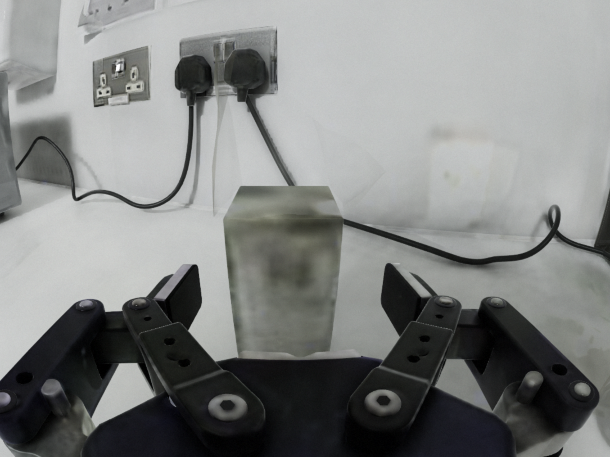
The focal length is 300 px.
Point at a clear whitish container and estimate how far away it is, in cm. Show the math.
Position in the image: (293, 197)
Edge pixels: (213, 201), (357, 204)
Size in pixels = √((357 - 213)² + (204 - 201)²) = 144 px
True size ≈ 4.6 cm
Distance = focal length × true size / size in pixels = 300 × 4.6 / 144 = 9.6 cm
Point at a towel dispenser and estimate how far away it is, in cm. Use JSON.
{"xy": [7, 25], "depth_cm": 33.1}
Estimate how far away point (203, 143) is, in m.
0.406
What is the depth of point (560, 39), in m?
0.219
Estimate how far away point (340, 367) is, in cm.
6.0
